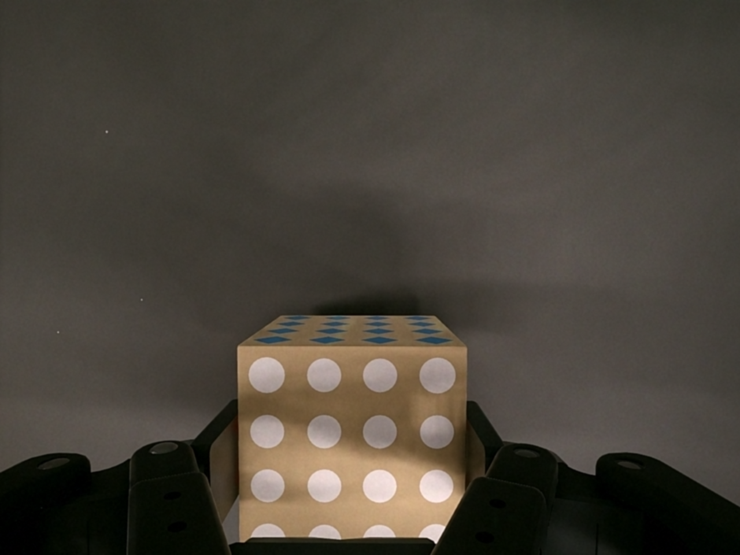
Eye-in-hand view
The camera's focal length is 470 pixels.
(1) Is the spot at (x=285, y=184) nearer than 30cm to the camera or not? Reply YES or NO.
Solution: YES
(2) How far apart, point to point, are the spot at (x=168, y=319) and the spot at (x=714, y=421) in cm?
Solution: roughly 23.0cm
(3) From the spot at (x=160, y=25), how far is the spot at (x=714, y=21) in cm?
Solution: roughly 22.0cm
